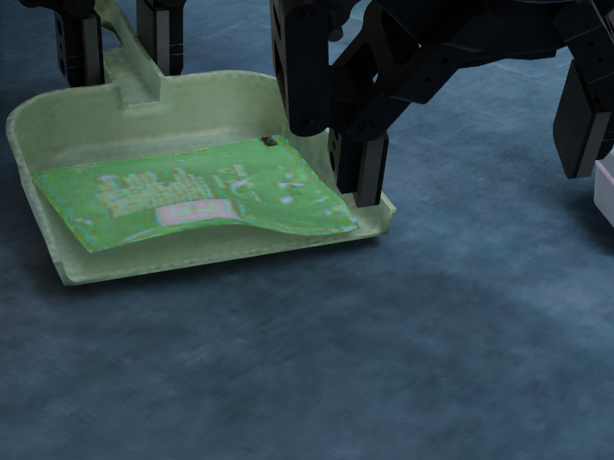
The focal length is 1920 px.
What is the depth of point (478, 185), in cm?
74.5
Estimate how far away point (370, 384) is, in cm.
60.1
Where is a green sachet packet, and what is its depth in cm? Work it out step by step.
Pixel: (99, 192)
Edge pixels: (50, 203), (324, 182)
Apparent size = sqrt((324 - 50)^2 + (203 - 182)^2) = 275 px
Actual size ≈ 10.0 cm
Distance = focal length * actual size / apparent size = 1920 * 10.0 / 275 = 69.8 cm
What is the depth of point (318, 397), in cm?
59.3
